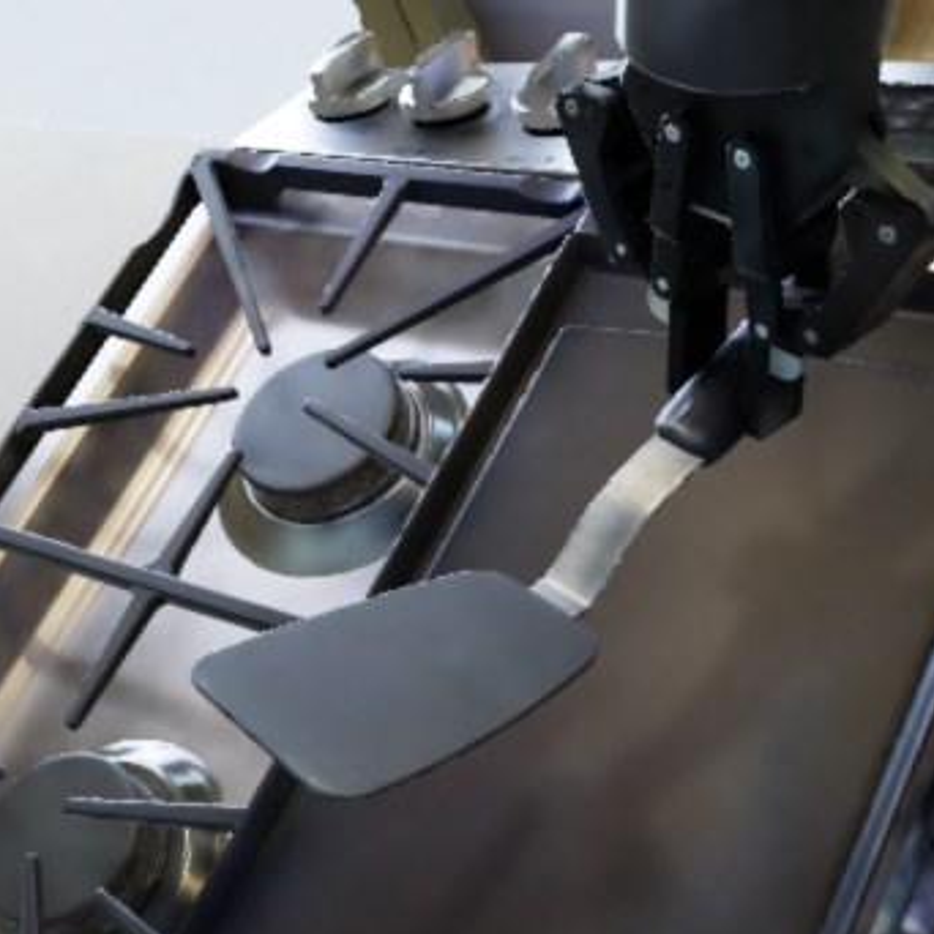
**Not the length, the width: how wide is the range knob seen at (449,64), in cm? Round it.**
5 cm.

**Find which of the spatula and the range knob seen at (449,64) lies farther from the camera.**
The range knob.

